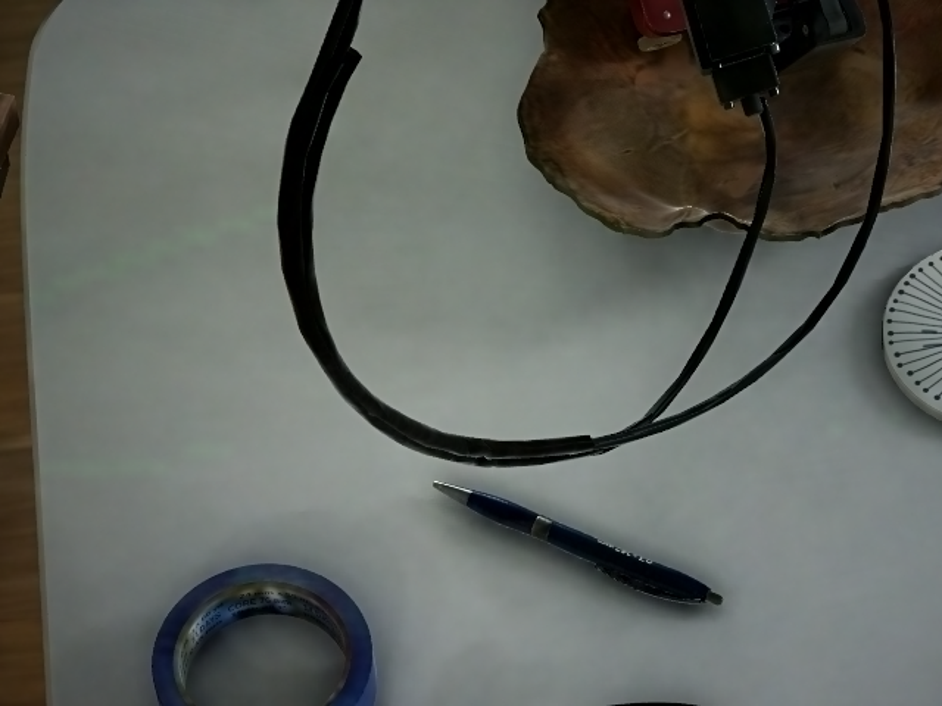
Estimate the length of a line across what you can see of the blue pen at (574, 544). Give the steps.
True span ≈ 14.1 cm
Endpoints: (434, 487), (719, 605)
Apparent span = sqrt((719 - 434)^2 + (605 - 487)^2) = 308 px
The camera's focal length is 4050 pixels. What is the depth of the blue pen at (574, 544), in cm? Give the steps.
Depth = focal length * true span / apparent span = 4050 * 14.1 / 308 = 185.4 cm
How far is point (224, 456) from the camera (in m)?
1.84
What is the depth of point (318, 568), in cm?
180.3
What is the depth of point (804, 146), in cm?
190.6
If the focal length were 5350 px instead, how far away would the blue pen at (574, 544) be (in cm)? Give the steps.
Depth = focal length * true span / apparent span = 5350 * 14.1 / 308 = 244.9 cm
